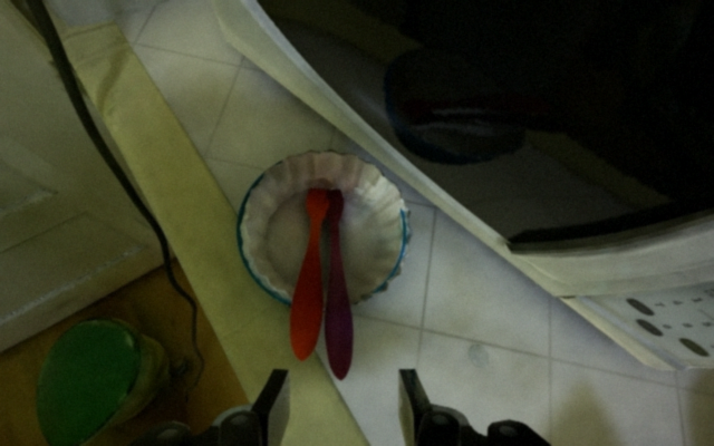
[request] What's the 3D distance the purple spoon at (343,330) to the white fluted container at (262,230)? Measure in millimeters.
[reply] Estimated: 102 millimeters.
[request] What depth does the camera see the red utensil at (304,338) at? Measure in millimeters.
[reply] 208 millimeters.
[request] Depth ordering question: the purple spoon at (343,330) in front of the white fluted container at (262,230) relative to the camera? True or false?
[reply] True
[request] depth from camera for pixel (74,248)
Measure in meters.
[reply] Depth: 0.840 meters.
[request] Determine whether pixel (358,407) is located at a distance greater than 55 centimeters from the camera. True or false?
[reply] False
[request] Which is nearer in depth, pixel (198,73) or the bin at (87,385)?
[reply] Pixel (198,73), it seems.
